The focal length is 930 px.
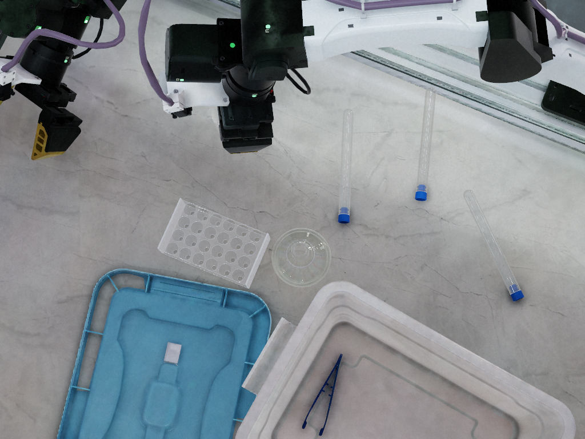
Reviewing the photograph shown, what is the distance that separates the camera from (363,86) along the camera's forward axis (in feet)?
4.277

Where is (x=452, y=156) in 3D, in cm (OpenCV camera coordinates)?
(22.0, -8.7, 127.6)

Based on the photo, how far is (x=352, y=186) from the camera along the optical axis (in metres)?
1.273

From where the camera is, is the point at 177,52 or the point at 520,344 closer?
the point at 177,52

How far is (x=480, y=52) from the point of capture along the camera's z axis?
3.170ft

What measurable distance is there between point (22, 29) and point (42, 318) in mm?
396

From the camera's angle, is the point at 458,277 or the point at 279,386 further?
the point at 458,277

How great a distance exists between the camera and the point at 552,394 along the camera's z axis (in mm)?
1200

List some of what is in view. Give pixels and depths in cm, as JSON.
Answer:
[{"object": "clear glass flask", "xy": [304, 258], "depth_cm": 117.0}, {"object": "blue tweezers", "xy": [339, 360], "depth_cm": 120.9}, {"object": "clear test tube rack", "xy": [181, 212], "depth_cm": 124.6}]

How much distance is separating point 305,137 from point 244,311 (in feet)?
0.843

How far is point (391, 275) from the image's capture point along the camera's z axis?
124.3 cm

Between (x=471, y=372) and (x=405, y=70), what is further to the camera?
(x=405, y=70)

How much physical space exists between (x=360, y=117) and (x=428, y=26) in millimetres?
400

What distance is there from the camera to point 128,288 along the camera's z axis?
125.0 cm

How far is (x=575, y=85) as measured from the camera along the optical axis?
3.560ft

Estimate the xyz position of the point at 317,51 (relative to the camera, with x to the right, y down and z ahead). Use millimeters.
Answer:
(25, -167, 920)

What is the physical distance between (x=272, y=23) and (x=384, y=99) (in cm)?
41.9

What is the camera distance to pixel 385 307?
41.77 inches
